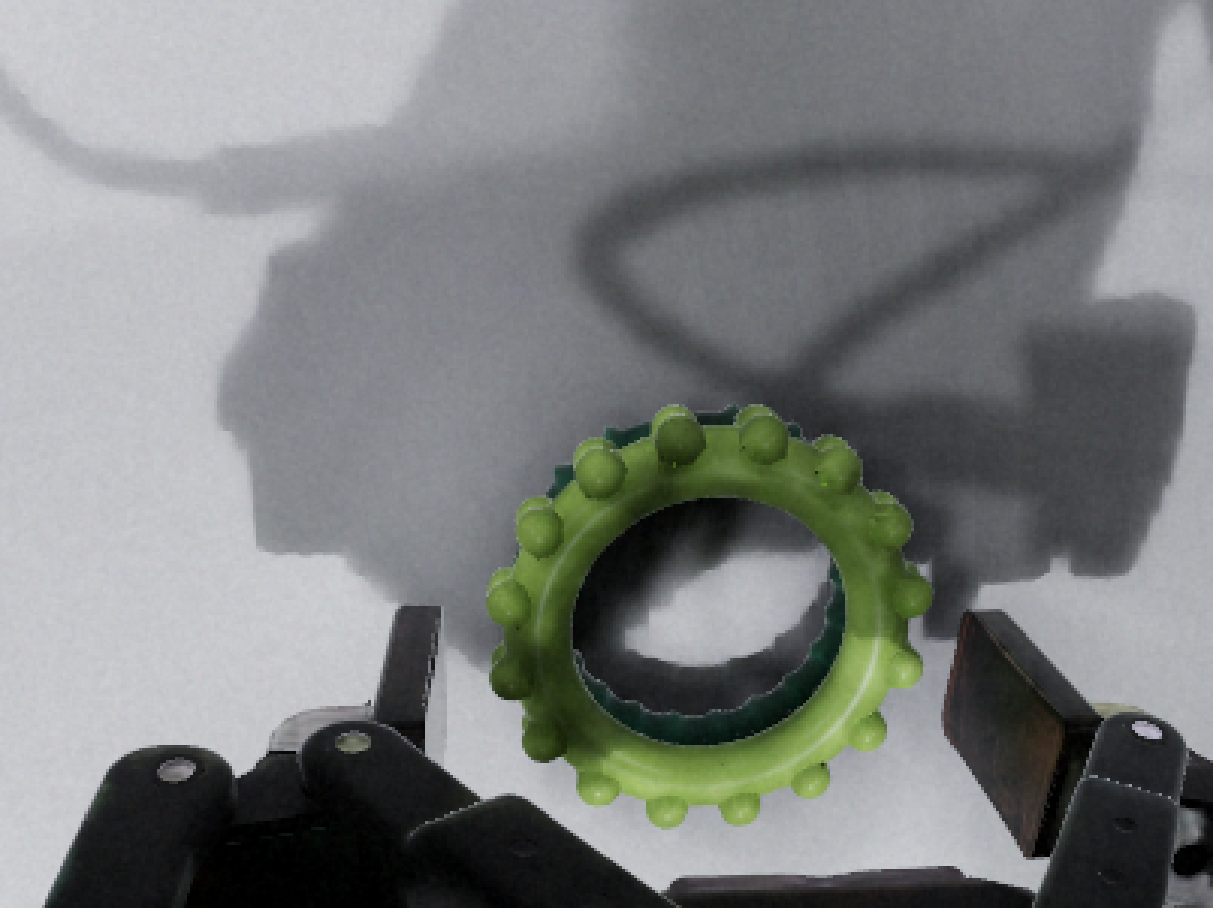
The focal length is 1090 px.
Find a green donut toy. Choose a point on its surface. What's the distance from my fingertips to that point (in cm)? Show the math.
Where the fingertips would meet: at (697, 621), depth ≈ 16.9 cm
Green donut toy: at (565, 725), depth ≈ 16.3 cm
Forward = object depth - fingertip depth = 16.3 - 16.9 = -0.6 cm
Right of the fingertips ≈ -2.1 cm
Down from the fingertips ≈ 1.5 cm
Total distance = √(forward² + right² + down²) = √((-0.6)² + (-2.1)² + 1.5²) = 2.6 cm
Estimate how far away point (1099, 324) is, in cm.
15.6
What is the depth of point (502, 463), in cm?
17.1
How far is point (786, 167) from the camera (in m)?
0.15
